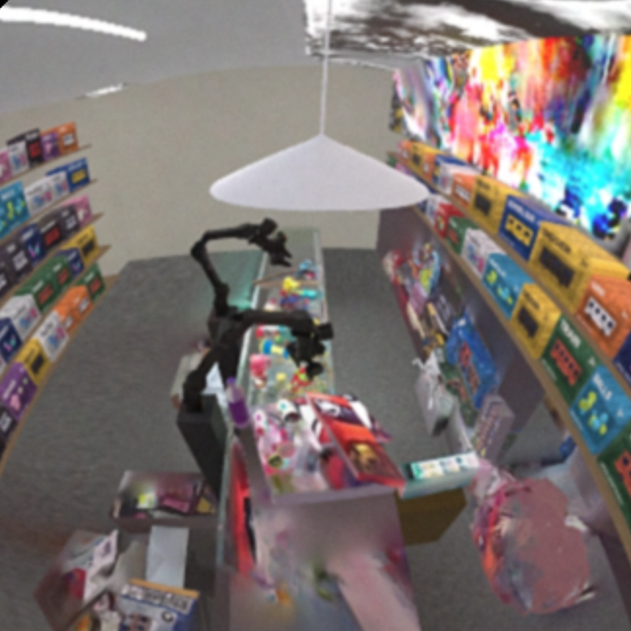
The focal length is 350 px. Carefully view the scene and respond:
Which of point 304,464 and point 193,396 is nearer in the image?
point 304,464

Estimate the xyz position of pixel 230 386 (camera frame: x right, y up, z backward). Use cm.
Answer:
(-26.5, -21.4, -104.0)

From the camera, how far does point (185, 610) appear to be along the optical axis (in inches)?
41.11

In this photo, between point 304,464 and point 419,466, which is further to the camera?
point 419,466

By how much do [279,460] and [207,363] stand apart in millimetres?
419

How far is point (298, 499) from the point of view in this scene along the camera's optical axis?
0.892m

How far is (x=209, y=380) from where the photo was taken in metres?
2.326

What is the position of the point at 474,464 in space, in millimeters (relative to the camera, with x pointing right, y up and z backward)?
(678, -631, -1280)

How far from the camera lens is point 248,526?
2.785 feet

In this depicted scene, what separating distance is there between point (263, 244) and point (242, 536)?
3.786ft

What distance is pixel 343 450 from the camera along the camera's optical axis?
91.3 cm

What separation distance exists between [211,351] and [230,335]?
0.107 meters

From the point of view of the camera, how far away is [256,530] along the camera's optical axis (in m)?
0.839

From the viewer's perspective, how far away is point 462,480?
132.9 centimetres

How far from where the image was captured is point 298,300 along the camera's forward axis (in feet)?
5.853

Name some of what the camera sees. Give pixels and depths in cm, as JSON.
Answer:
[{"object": "blue toy box", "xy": [187, 626], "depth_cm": 97.9}, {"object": "red box", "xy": [353, 437], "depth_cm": 94.8}]

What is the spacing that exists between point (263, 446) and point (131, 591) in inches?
42.75
